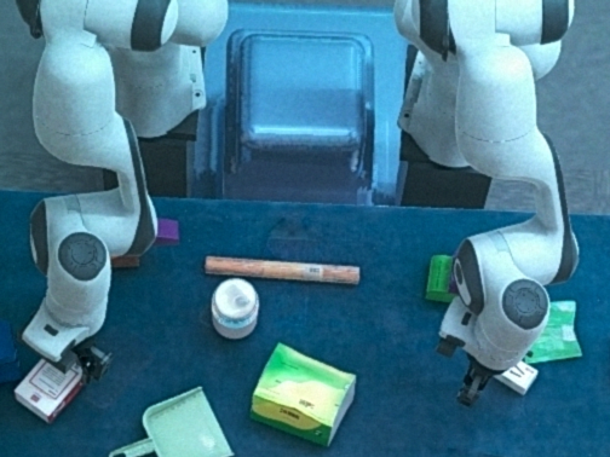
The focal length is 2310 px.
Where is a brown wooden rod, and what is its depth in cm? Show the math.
Location: (326, 272)
Edges: (205, 264), (359, 275)
Size in the image = √((359 - 205)² + (275 - 264)²) = 154 px
Physical size ≈ 24.2 cm
Distance = focal length × physical size / size in the image = 2310 × 24.2 / 154 = 363.0 cm
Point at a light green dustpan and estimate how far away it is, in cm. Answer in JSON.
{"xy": [185, 421], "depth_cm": 356.6}
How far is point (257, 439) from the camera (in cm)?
356.9
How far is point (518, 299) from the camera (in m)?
3.244
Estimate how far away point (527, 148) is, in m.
3.159
